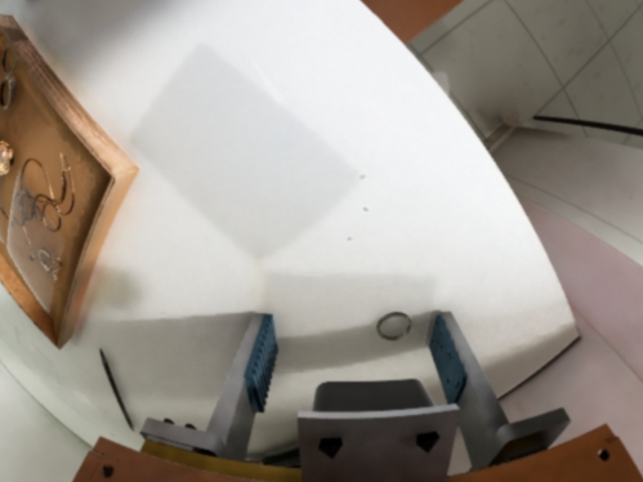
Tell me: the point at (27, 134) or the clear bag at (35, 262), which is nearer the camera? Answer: The point at (27, 134) is nearer the lens.
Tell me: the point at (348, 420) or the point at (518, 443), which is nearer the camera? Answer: The point at (348, 420) is nearer the lens.
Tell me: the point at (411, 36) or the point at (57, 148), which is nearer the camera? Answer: The point at (57, 148) is nearer the lens.
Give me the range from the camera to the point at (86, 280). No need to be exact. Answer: It's about 14 centimetres away.
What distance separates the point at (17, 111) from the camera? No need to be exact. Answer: Roughly 10 centimetres.
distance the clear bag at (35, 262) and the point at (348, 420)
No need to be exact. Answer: It comes to 20 centimetres.
